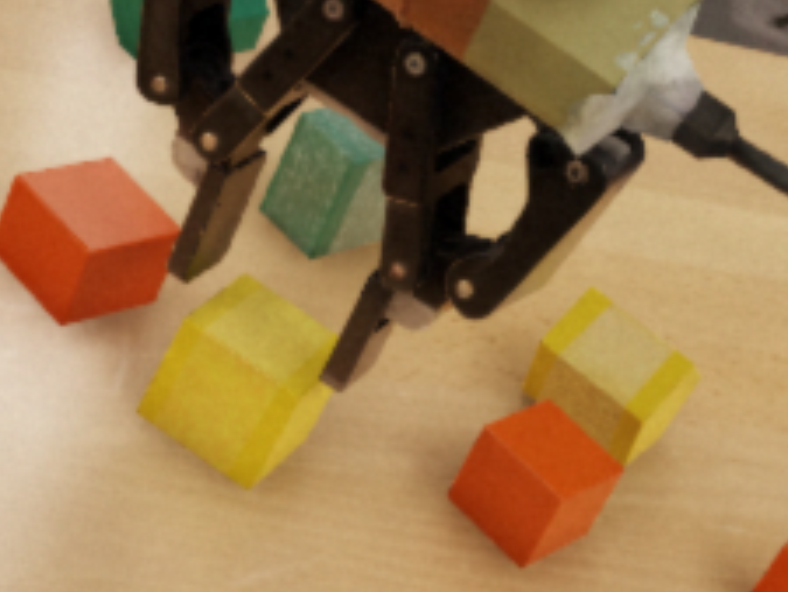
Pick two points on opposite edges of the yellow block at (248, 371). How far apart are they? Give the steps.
Actual span ~ 5.0 cm
Opposite edges: (194, 454), (293, 305)
Span in pixels = sqrt((293 - 194)**2 + (454 - 305)**2) = 179 px
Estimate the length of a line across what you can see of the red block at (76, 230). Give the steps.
Actual span ~ 5.3 cm
Opposite edges: (21, 171), (145, 304)
Span in pixels = sqrt((145 - 21)**2 + (304 - 171)**2) = 182 px
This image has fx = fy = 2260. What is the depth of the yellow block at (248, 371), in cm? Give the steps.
Depth = focal length * actual span / span in pixels = 2260 * 5.0 / 179 = 63.1 cm
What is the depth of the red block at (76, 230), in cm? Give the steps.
Depth = focal length * actual span / span in pixels = 2260 * 5.3 / 182 = 65.8 cm
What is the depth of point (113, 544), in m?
0.576
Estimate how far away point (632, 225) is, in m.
0.806
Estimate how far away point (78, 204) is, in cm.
63.4
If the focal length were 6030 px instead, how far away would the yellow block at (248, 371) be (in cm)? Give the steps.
Depth = focal length * actual span / span in pixels = 6030 * 5.0 / 179 = 168.4 cm
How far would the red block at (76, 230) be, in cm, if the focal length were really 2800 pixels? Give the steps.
Depth = focal length * actual span / span in pixels = 2800 * 5.3 / 182 = 81.5 cm
